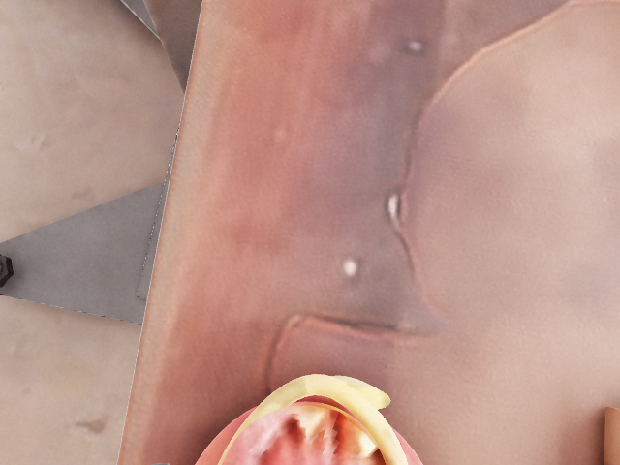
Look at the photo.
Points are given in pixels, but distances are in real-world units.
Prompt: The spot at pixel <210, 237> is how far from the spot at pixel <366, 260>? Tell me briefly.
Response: Around 56 mm, point to point.

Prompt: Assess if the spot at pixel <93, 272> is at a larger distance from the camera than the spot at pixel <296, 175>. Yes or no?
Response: yes

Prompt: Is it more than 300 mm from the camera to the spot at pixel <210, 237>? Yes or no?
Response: no

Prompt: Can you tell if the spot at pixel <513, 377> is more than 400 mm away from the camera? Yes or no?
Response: no

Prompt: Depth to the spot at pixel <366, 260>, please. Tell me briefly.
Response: It's roughly 176 mm from the lens.

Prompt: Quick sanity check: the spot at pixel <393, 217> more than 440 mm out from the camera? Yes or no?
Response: no

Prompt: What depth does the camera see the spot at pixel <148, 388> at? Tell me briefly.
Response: Looks like 165 mm.

